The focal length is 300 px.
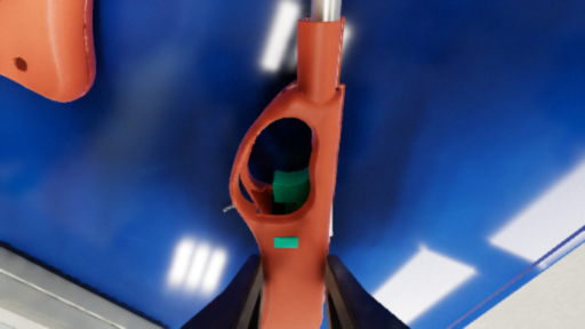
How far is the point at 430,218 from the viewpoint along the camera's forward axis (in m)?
0.141

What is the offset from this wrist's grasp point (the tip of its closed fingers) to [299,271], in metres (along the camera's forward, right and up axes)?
(-0.009, 0.002, 0.000)

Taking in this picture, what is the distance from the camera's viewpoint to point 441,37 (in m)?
0.097

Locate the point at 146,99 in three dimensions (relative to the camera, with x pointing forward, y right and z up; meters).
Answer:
(0.113, -0.055, 0.025)

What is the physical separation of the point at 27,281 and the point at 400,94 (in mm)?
206

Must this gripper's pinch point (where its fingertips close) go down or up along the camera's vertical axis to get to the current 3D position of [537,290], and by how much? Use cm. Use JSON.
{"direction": "down", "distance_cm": 53.0}

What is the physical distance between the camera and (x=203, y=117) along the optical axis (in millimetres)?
116

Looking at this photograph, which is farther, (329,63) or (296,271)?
(296,271)

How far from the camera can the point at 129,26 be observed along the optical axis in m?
0.099

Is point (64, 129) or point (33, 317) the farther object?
point (33, 317)

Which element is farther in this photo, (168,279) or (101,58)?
(168,279)

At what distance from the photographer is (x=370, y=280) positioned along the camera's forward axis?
0.548 feet

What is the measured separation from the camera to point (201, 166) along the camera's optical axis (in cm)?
12.8

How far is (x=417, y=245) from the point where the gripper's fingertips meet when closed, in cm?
6.5

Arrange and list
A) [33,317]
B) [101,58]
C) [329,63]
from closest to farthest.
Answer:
[329,63], [101,58], [33,317]

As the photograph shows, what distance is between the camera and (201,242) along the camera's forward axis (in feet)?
0.507

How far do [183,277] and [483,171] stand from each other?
0.163 m

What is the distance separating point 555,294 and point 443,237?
175.1 centimetres

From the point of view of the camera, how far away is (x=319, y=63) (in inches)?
3.22

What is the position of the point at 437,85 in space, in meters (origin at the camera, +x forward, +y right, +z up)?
(0.106, 0.052, 0.028)

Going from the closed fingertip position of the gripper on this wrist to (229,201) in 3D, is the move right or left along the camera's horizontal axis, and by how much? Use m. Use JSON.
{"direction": "left", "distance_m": 0.030}

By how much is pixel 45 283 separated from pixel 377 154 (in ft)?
0.619

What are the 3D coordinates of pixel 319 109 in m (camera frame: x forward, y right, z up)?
(0.088, 0.008, 0.017)

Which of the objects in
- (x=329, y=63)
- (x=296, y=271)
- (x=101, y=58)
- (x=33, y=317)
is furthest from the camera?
(x=33, y=317)

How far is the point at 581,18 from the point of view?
3.67 inches

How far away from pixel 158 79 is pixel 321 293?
4.47 inches

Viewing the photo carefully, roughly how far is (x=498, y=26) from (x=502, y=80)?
0.019 meters
